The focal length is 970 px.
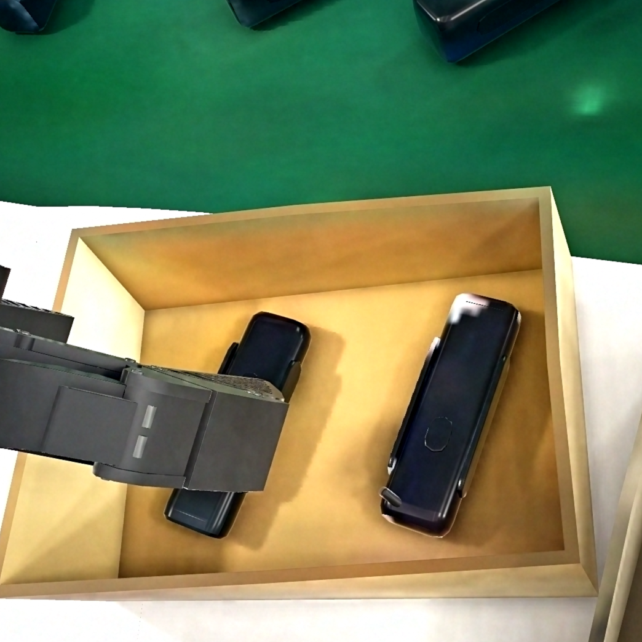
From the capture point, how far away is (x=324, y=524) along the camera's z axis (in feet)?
1.232

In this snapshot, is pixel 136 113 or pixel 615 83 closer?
pixel 615 83

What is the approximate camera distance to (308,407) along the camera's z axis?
39.7 centimetres

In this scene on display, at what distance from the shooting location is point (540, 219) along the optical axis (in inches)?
13.52

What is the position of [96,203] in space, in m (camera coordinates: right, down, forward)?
(-0.113, -0.059, 0.488)

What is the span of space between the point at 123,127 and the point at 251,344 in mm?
171

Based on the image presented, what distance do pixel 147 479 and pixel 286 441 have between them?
0.175 meters

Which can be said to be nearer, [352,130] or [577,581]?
[577,581]

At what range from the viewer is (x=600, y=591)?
0.923 feet

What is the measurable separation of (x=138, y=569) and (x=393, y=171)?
0.209m

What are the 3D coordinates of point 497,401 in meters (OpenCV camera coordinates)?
(0.067, 0.030, 0.370)

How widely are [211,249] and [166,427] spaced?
0.584ft

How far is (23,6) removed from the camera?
52.5cm

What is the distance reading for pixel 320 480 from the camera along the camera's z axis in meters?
0.383

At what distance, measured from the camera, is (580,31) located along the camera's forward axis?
0.455 m

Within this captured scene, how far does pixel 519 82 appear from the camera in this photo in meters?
0.452

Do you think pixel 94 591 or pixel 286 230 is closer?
pixel 94 591
